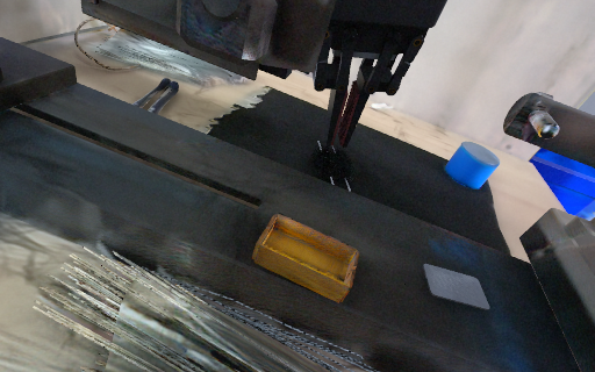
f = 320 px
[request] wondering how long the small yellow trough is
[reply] roughly 5.2 centimeters
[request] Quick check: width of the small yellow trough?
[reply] roughly 3.1 centimeters
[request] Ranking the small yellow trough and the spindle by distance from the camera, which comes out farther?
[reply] the small yellow trough
